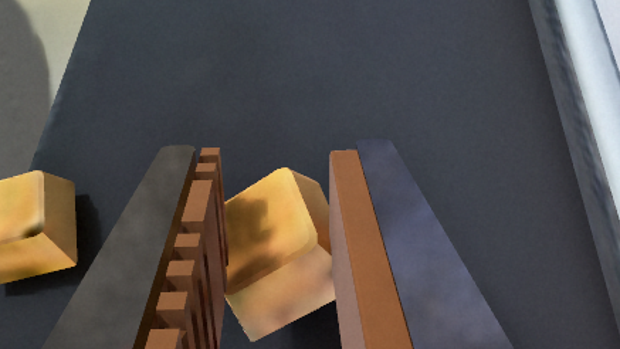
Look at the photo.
**Question:** Along the optical axis, what's the offset from the surface at (310, 280) to the surface at (569, 226)?
A: 4.5 centimetres
B: 2.7 centimetres
**Answer:** B

**Question:** Which is the far one, the surface at (301, 298) or the surface at (256, 21)?
A: the surface at (301, 298)
B: the surface at (256, 21)
**Answer:** B

**Question:** What's the distance between the surface at (545, 321) and the surface at (92, 112)?
A: 9.3 centimetres
B: 25.8 centimetres
C: 5.5 centimetres
D: 15.5 centimetres
**Answer:** A

**Question:** Calculate the distance from the surface at (301, 298) to the surface at (274, 122).
A: 7.5 centimetres
B: 4.8 centimetres
**Answer:** B

**Question:** dist the surface at (256, 21) to the surface at (310, 280)?
A: 7.1 centimetres
B: 12.4 centimetres
C: 2.3 centimetres
D: 4.0 centimetres
**Answer:** A

**Question:** Can you tell how far the surface at (92, 112) is from the camera?
A: 11.9 centimetres
B: 20.7 centimetres
**Answer:** A

**Question:** When you look at this picture and think about how far things are from the camera, which would you say is nearer, the surface at (274, 122) or the surface at (545, 321)?
A: the surface at (545, 321)
B: the surface at (274, 122)
**Answer:** A

